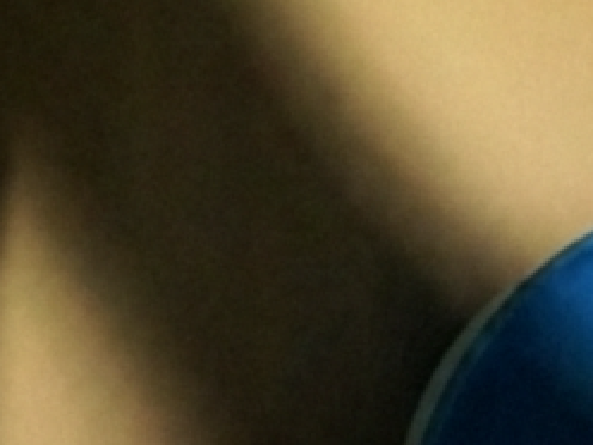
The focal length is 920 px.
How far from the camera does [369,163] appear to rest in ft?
0.657

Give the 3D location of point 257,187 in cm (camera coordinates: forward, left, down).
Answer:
(19.5, 0.8, -0.8)

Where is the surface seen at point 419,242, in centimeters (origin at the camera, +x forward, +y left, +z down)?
(20.3, -2.8, 0.4)

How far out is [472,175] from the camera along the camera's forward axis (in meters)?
0.205

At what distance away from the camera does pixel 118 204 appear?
19.0cm

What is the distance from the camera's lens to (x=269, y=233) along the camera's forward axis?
0.196 metres

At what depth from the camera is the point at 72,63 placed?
0.187 metres

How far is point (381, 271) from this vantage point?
0.202 metres

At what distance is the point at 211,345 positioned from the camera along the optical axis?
19.5 cm

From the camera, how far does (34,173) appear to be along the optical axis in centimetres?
18.6

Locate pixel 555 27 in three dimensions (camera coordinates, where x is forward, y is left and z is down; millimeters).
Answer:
(208, -61, -46)

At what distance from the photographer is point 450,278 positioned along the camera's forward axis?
20.5 centimetres
